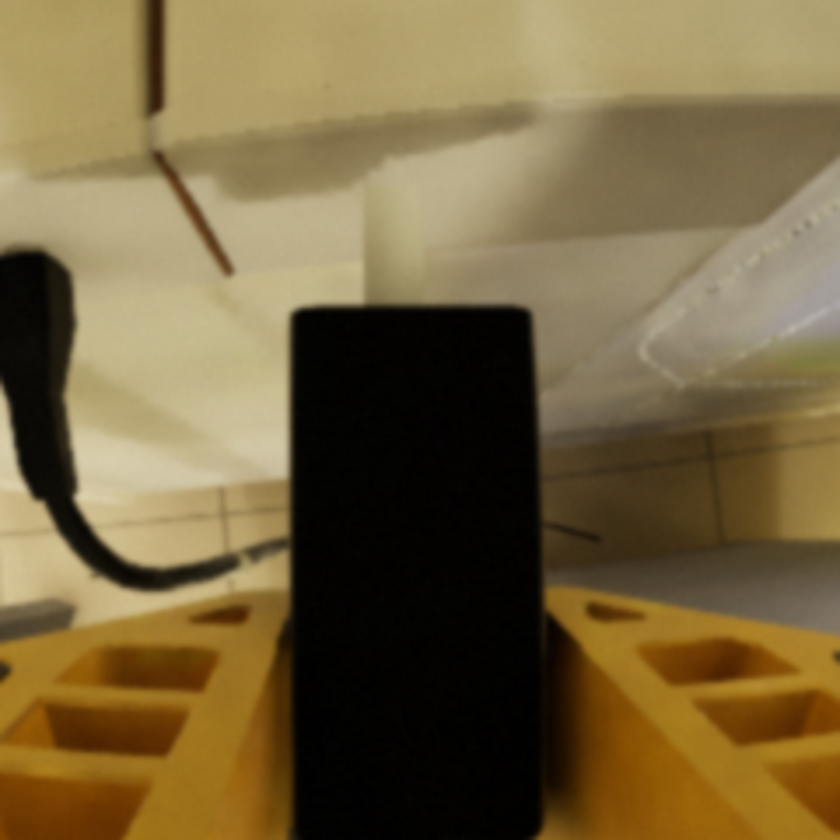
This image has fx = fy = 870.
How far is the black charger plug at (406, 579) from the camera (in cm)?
7.5
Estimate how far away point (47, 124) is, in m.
0.13
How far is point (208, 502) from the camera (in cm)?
137.4
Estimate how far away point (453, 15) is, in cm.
12.3
